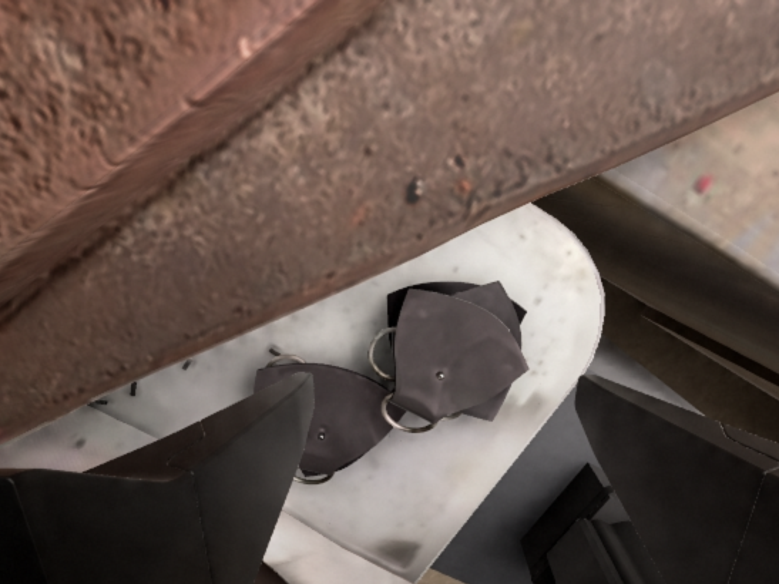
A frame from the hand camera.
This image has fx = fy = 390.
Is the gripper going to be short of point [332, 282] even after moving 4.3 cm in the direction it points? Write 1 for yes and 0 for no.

0

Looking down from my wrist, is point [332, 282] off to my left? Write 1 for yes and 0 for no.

1

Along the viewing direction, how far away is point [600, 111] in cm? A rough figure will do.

11 cm

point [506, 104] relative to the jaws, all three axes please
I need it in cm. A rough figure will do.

Right: 2 cm; up: 8 cm; forward: 3 cm

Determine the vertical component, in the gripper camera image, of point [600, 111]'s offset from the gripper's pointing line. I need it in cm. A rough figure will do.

Up: 8 cm

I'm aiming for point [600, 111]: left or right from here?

Right

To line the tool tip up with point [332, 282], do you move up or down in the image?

Up

